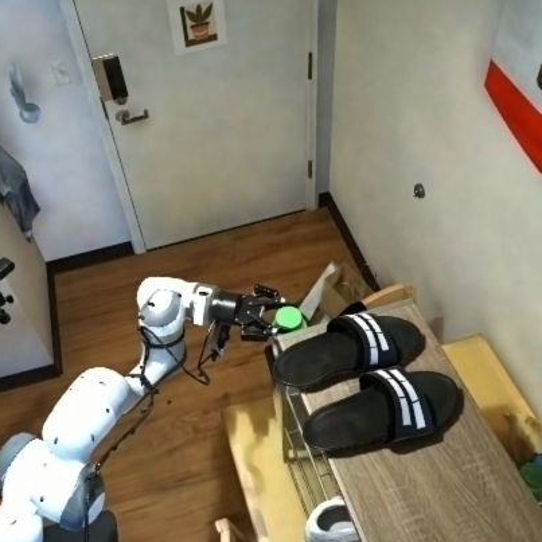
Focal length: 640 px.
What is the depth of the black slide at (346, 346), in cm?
126.7
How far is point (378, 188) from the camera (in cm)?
261.2
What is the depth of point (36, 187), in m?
2.899
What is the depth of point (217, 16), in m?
2.468
